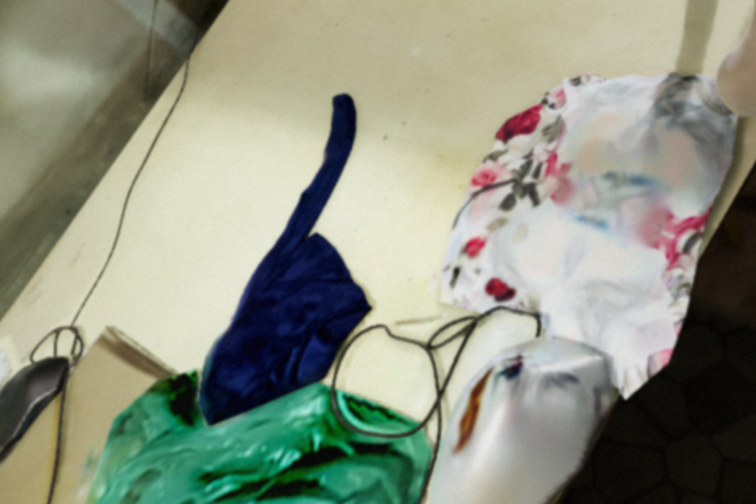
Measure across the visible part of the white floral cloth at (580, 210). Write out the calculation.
Physical span ≈ 49.4 cm
Edges: (471, 178), (700, 247)
Apparent span = sqrt((700 - 471)^2 + (247 - 178)^2) = 239 px
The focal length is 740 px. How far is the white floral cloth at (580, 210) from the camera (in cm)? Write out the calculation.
Distance from the camera = focal length * physical span / apparent span = 740 * 49.4 / 239 = 153.0 cm
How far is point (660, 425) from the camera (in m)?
2.038
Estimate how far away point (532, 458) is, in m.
1.278
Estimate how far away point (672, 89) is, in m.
1.437
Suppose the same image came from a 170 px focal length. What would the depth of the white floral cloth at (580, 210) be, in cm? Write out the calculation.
Distance from the camera = focal length * physical span / apparent span = 170 * 49.4 / 239 = 35.1 cm
